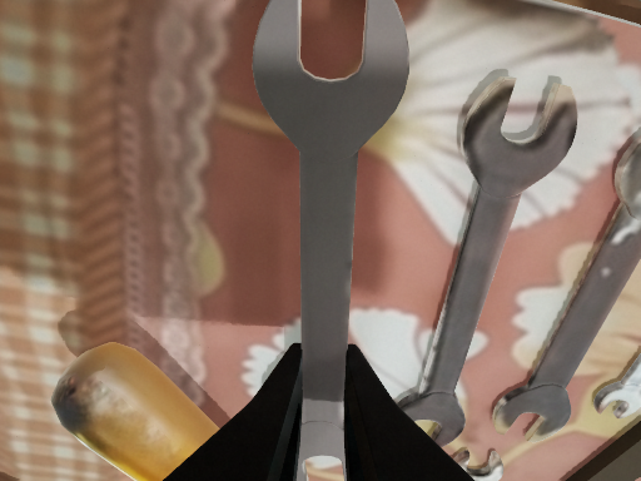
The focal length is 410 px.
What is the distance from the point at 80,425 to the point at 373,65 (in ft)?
0.386

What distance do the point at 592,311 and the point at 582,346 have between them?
0.013m

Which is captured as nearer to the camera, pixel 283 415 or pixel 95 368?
pixel 283 415

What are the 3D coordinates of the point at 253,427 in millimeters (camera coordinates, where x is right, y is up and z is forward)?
(-11, -32, 70)

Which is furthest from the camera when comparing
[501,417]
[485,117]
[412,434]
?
[501,417]

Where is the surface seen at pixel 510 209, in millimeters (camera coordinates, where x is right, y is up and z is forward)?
(49, 8, 106)

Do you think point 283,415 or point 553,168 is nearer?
point 283,415

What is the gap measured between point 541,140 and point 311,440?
103 mm

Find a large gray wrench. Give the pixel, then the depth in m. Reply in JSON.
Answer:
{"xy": [356, 114], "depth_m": 0.080}

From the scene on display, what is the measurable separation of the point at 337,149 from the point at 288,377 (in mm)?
50

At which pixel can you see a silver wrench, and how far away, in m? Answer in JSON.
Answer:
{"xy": [631, 391], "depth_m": 0.134}

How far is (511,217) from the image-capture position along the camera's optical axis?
107 millimetres

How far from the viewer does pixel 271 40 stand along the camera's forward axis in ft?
0.246

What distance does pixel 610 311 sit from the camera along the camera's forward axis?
0.121 meters

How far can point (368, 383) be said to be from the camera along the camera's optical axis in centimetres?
8.8

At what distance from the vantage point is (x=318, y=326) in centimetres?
10.4

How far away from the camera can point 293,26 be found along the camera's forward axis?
0.074 meters

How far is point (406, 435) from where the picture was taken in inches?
2.71

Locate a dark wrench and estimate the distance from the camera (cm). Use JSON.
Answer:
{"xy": [547, 382], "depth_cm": 13.4}

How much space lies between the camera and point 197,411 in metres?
0.136
